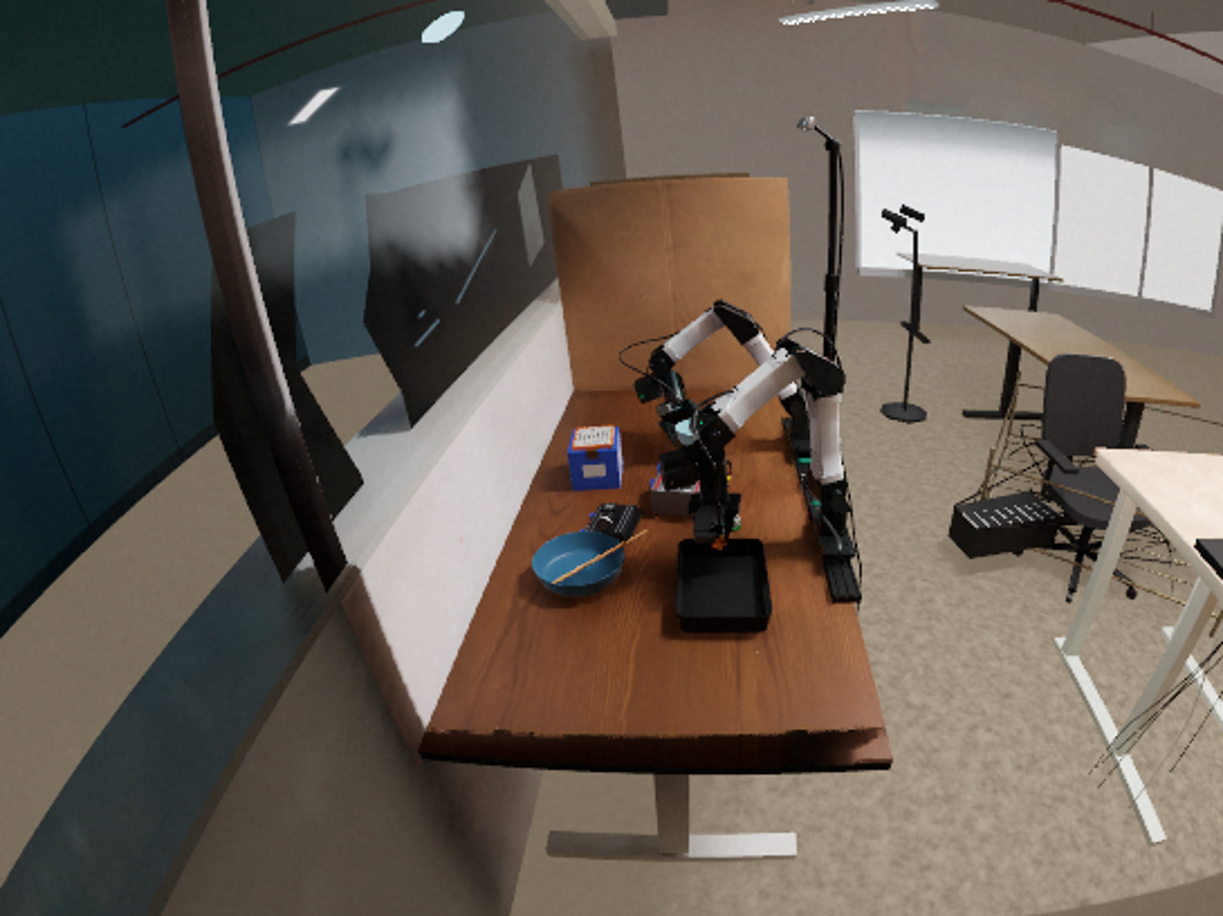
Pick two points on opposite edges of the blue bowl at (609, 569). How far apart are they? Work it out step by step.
Physical size ~ 19.9 cm
Edges: (532, 564), (623, 564)
Apparent size = 623 - 532 = 91 px
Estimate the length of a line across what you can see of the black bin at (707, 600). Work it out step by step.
Physical size ~ 19.1 cm
Edges: (677, 585), (769, 585)
Apparent size = 769 - 677 = 92 px
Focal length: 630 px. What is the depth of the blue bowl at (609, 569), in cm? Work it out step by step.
Depth = focal length * physical size / apparent size = 630 * 19.9 / 91 = 137.8 cm
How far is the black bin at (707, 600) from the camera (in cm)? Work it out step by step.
Depth = focal length * physical size / apparent size = 630 * 19.1 / 92 = 130.8 cm
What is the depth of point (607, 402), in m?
2.222
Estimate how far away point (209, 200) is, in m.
0.523
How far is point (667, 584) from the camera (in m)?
1.329
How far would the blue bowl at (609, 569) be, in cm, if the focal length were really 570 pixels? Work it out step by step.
Depth = focal length * physical size / apparent size = 570 * 19.9 / 91 = 124.6 cm
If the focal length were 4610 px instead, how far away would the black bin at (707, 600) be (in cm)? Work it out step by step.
Depth = focal length * physical size / apparent size = 4610 * 19.1 / 92 = 957.1 cm
